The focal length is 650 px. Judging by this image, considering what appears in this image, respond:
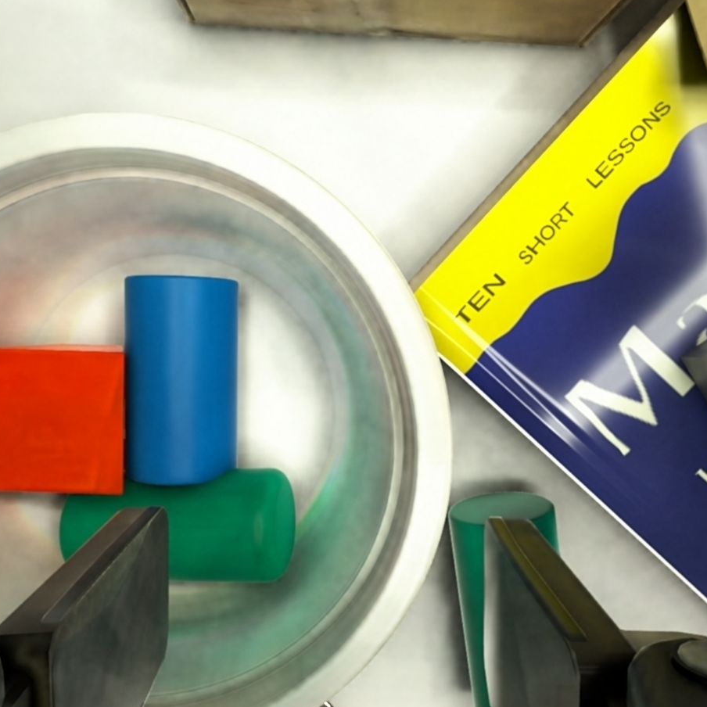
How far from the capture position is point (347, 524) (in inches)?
7.21

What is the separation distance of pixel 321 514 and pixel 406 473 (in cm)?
5.1

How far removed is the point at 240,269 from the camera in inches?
7.95

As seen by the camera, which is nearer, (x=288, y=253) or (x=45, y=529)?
(x=288, y=253)

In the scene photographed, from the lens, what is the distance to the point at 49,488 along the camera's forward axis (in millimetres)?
180

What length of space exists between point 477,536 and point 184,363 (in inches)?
3.74

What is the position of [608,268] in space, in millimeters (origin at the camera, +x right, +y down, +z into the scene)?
(64, -21, 165)

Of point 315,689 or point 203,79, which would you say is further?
point 203,79

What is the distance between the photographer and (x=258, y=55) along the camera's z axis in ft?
0.67

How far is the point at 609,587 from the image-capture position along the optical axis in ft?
0.71

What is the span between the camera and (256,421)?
21.0 cm

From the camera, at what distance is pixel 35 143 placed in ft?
0.47

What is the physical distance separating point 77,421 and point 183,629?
0.07m

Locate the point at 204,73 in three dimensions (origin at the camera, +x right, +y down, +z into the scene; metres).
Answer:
(-0.047, -0.088, 0.203)

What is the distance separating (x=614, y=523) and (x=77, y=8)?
23.7 cm

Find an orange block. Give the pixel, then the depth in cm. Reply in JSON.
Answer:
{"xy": [29, 431], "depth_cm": 17.8}

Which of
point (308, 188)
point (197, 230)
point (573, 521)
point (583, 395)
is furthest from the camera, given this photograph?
point (573, 521)

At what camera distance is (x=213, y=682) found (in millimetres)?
166

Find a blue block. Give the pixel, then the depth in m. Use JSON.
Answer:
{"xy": [166, 342], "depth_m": 0.174}
